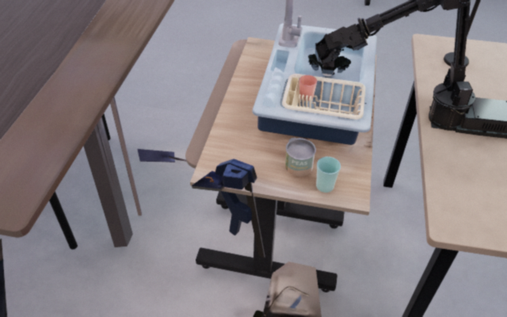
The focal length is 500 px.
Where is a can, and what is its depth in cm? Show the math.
Location: (298, 166)
Edge pixels: (285, 162), (312, 166)
Size in the image = sqrt((312 - 285)^2 + (166 - 162)^2) = 27 px
Actual size: about 6.1 cm
Distance from the camera = focal length * actual size / size in the image = 500 * 6.1 / 27 = 113.0 cm
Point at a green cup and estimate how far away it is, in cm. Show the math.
Location: (325, 183)
Edge pixels: (327, 192), (329, 156)
Size in the image = sqrt((329 - 327)^2 + (192 - 156)^2) = 36 px
Actual size: about 7.7 cm
Distance from the camera = focal length * actual size / size in the image = 500 * 7.7 / 36 = 106.9 cm
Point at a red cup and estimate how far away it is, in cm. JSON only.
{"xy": [304, 84], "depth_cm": 122.6}
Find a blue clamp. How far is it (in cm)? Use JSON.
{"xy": [240, 211], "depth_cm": 113.5}
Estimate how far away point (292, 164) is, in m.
1.099
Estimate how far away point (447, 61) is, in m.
1.469
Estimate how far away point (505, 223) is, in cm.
107.6
